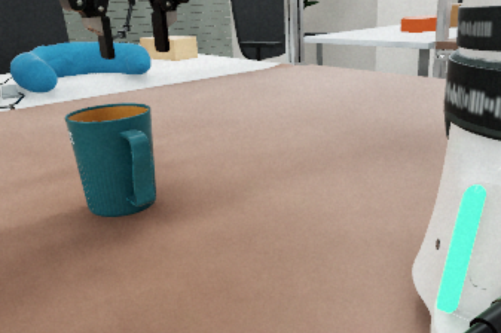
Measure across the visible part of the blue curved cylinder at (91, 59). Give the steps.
True span ≈ 35.9 cm
Edge pixels: (10, 75), (145, 49)
Apparent span = sqrt((145 - 10)^2 + (75 - 49)^2) = 137 px
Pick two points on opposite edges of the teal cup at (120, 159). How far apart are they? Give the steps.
True span ≈ 7.2 cm
Edge pixels: (77, 164), (154, 156)
Apparent span = sqrt((154 - 77)^2 + (164 - 156)^2) = 77 px
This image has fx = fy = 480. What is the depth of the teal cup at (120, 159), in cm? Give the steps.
Distance = focal length * true span / apparent span = 480 * 7.2 / 77 = 44.9 cm
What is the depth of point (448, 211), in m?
0.258
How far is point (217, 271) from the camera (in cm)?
36.8
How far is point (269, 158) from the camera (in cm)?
61.6
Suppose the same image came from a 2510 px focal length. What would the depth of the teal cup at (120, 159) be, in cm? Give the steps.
Distance = focal length * true span / apparent span = 2510 * 7.2 / 77 = 234.7 cm
